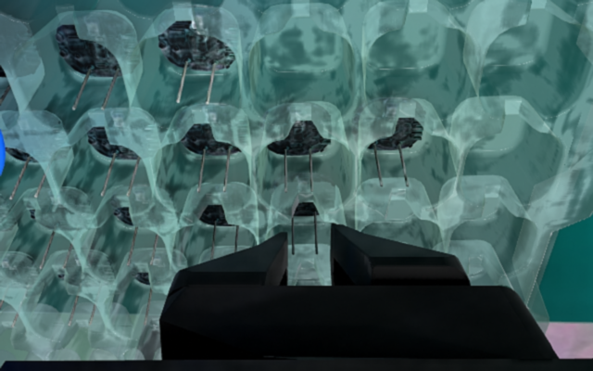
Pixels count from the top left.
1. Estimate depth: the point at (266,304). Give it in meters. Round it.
Depth: 0.11 m.
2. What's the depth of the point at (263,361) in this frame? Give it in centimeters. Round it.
Roughly 9 cm.
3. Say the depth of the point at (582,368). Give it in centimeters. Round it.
It's roughly 9 cm from the lens.
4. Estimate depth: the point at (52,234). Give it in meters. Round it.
Maybe 0.21 m.
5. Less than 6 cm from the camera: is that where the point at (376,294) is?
No
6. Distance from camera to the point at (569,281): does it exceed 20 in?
No
